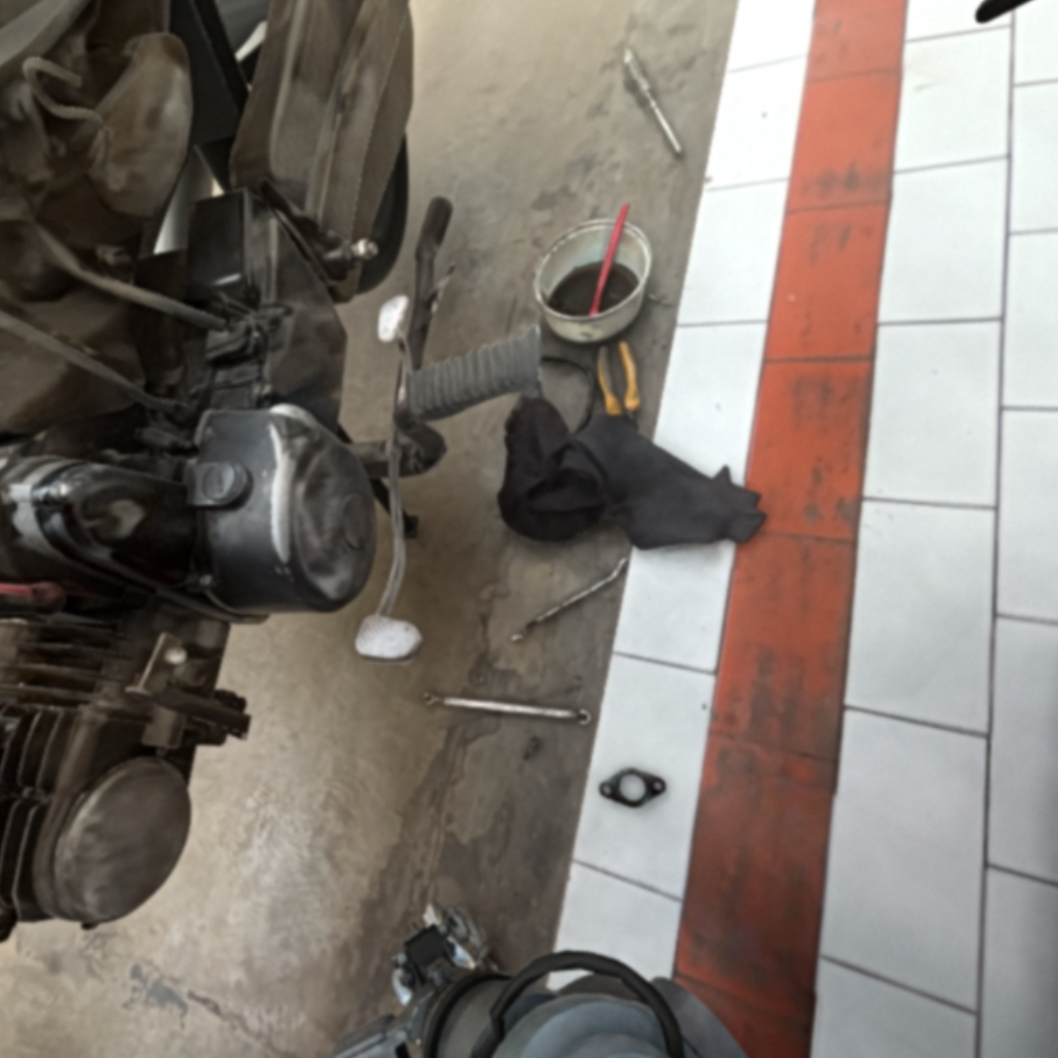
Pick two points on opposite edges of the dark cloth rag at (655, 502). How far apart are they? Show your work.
Actual size ≈ 27.9 cm
Edges: (507, 452), (753, 535)
Apparent size = sqrt((753 - 507)^2 + (535 - 452)^2) = 260 px
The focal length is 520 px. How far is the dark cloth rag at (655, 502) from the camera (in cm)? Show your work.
Depth = focal length * actual size / apparent size = 520 * 27.9 / 260 = 55.8 cm
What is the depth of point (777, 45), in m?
0.709
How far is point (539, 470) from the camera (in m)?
0.598
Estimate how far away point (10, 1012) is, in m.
0.683
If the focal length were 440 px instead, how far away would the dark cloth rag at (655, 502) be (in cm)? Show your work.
Depth = focal length * actual size / apparent size = 440 * 27.9 / 260 = 47.2 cm
